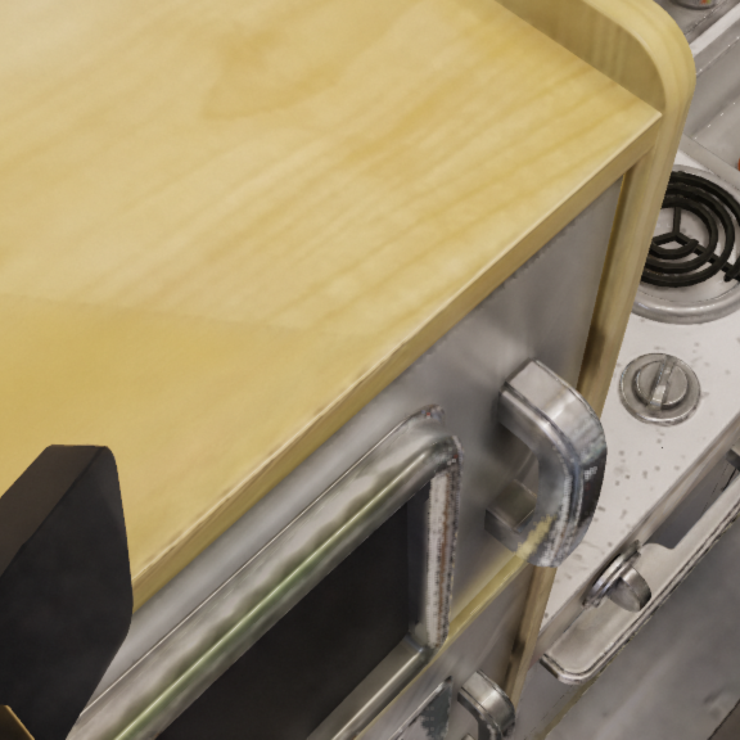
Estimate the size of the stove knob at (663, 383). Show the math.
Actual span ≈ 3.5 cm
Edge pixels: (638, 398), (684, 372)
Apparent span = √((684 - 638)² + (398 - 372)²) = 53 px
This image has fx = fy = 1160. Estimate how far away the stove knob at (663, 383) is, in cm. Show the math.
Depth = focal length × actual span / apparent span = 1160 × 3.5 / 53 = 76.6 cm
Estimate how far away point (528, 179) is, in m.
0.269
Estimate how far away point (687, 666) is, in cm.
123.4
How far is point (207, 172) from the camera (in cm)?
26.5
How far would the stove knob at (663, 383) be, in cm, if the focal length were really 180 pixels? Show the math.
Depth = focal length × actual span / apparent span = 180 × 3.5 / 53 = 11.9 cm
